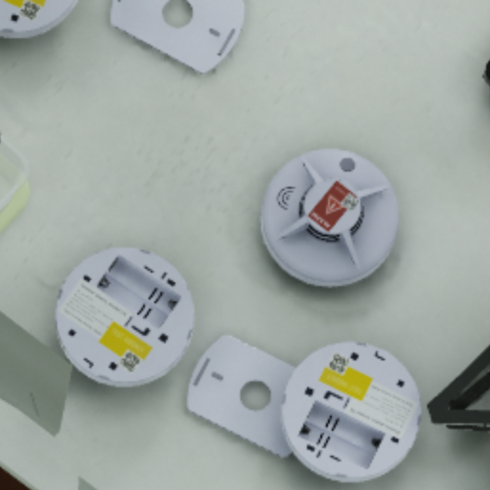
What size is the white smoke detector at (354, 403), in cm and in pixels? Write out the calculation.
True size ≈ 9.9 cm
Opposite edges: (319, 474), (382, 349)
Size in the image = √((382 - 319)² + (474 - 349)²) = 140 px
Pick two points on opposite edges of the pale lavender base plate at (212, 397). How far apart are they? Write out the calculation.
True size ≈ 6.1 cm
Opposite edges: (232, 432), (270, 355)
Size in the image = √((270 - 232)² + (432 - 355)²) = 86 px
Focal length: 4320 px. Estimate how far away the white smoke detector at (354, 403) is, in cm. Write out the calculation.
Distance from the camera = focal length × true size / size in the image = 4320 × 9.9 / 140 = 305.5 cm
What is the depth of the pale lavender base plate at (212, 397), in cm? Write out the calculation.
Distance from the camera = focal length × true size / size in the image = 4320 × 6.1 / 86 = 306.4 cm
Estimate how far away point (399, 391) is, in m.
2.99
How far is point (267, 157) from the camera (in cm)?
306.6
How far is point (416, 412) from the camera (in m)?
2.99
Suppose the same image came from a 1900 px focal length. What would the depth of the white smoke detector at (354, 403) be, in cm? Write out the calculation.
Distance from the camera = focal length × true size / size in the image = 1900 × 9.9 / 140 = 134.4 cm
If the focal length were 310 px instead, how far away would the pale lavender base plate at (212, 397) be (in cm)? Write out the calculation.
Distance from the camera = focal length × true size / size in the image = 310 × 6.1 / 86 = 22.0 cm
